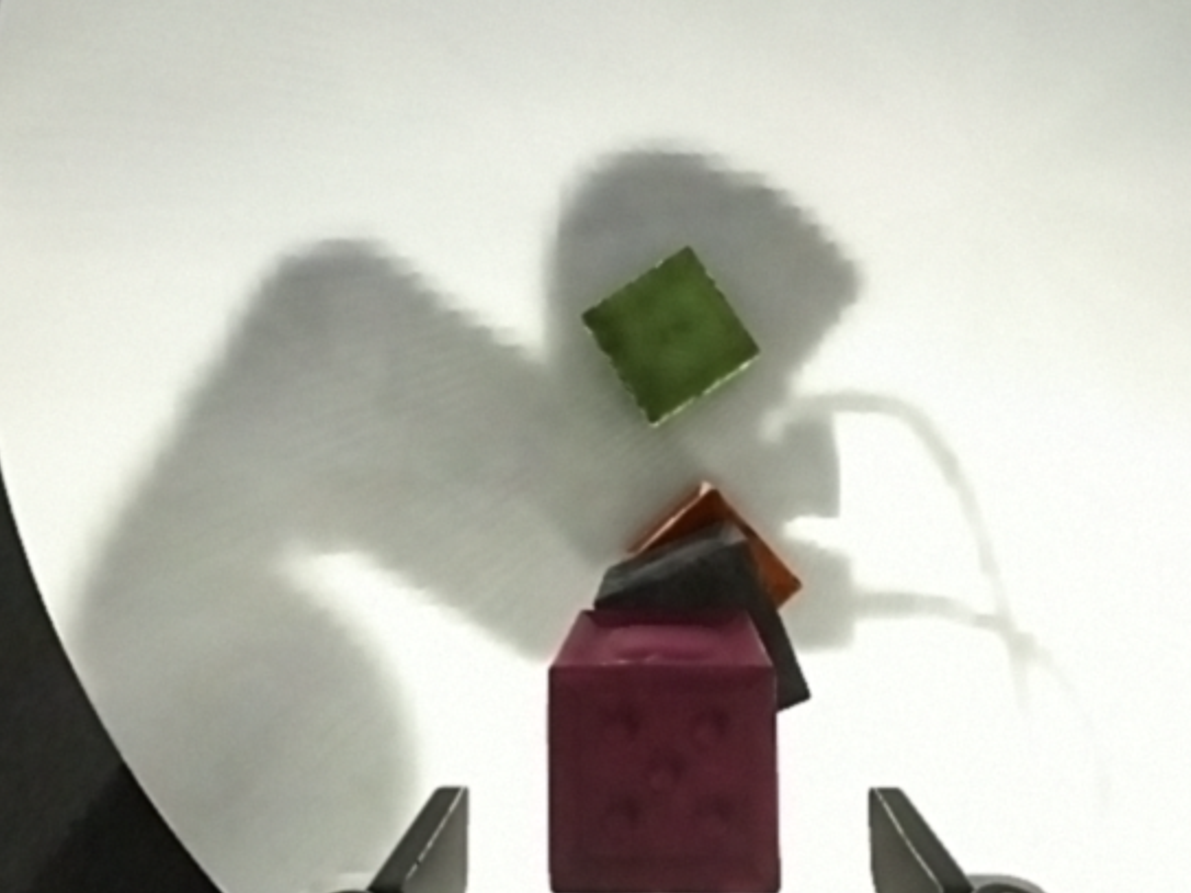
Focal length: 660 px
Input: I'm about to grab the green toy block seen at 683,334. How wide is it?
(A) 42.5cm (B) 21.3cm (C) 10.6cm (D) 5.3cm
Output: D
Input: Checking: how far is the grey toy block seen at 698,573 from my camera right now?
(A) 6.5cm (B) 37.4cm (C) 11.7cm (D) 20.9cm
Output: D
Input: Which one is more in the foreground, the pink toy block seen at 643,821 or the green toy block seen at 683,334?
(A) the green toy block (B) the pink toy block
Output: B
